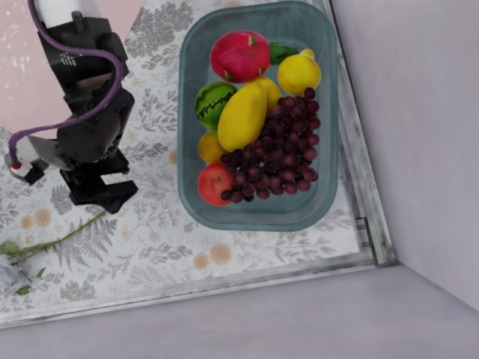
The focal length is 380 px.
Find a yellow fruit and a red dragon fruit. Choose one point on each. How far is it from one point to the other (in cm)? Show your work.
Yellow fruit: at (239, 123), depth ≈ 58.1 cm
Red dragon fruit: at (228, 62), depth ≈ 61.9 cm
Offset across the image ≈ 10.6 cm
Depth offset = 61.9 - 58.1 = 3.8 cm
Total distance = √(offset across the image² + depth offset²) = √(10.6² + 3.8²) = 11.3 cm
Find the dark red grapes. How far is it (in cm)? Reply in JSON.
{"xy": [278, 155], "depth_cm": 58.0}
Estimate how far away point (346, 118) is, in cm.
69.0
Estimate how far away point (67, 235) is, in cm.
76.7
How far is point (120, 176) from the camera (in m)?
0.75
